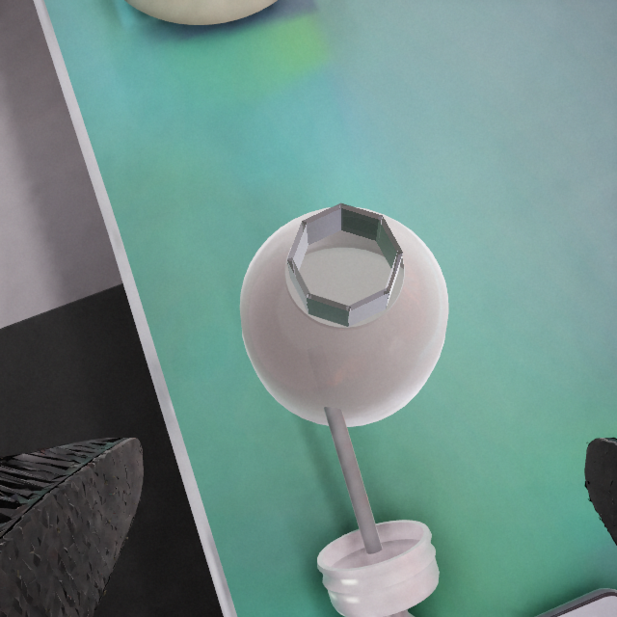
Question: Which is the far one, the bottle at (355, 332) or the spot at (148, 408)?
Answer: spot at (148, 408)

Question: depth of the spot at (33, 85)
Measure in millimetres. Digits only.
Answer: 1163

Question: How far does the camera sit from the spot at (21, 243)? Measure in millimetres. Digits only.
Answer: 1087

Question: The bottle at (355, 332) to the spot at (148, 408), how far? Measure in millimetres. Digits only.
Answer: 548

